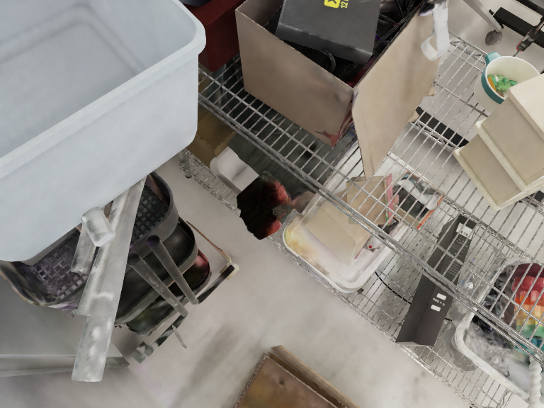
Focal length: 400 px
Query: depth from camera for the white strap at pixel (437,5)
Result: 694 mm.
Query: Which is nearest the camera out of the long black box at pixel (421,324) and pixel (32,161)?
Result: Pixel (32,161).
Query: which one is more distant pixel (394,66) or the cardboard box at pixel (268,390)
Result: The cardboard box at pixel (268,390).
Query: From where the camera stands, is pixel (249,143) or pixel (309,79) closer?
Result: Pixel (309,79).
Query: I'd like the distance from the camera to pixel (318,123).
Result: 792 mm.
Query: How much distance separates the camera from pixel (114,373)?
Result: 1143 mm.
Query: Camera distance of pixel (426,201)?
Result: 1175 mm.
